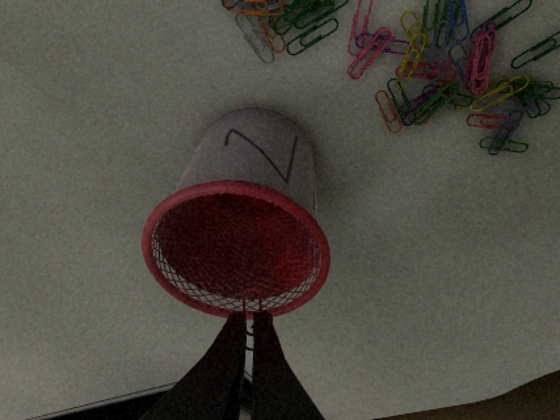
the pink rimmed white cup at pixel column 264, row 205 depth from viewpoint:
27 cm.
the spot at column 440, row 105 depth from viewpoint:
21 cm.
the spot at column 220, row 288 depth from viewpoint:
22 cm.
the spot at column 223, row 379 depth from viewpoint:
9 cm.
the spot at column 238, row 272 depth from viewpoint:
23 cm.
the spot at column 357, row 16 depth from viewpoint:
19 cm.
